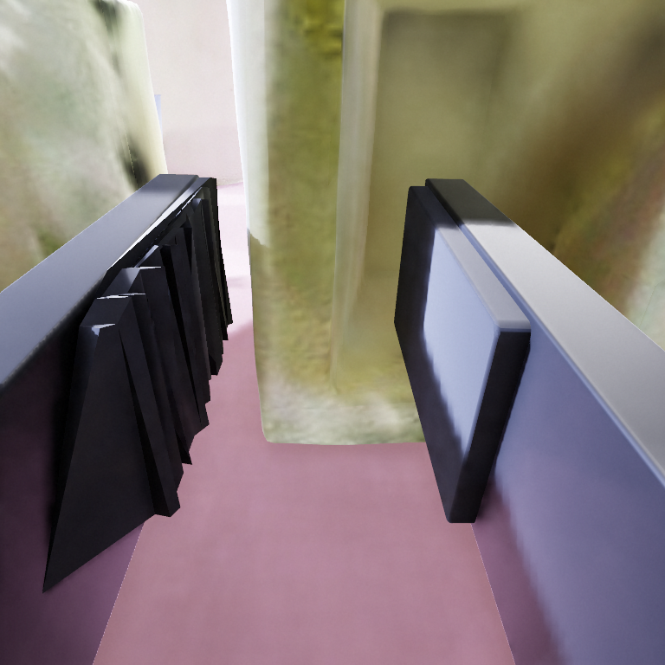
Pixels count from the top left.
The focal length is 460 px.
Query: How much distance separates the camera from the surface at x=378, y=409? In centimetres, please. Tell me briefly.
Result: 7.8 centimetres.
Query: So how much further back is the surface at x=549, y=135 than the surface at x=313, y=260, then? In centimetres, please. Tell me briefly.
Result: The surface at x=549, y=135 sits 2.5 centimetres further back.
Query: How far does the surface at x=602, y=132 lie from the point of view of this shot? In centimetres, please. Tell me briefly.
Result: 7.6 centimetres from the camera.
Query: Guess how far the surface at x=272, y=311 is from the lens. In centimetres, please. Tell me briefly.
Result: Depth: 6.8 centimetres.
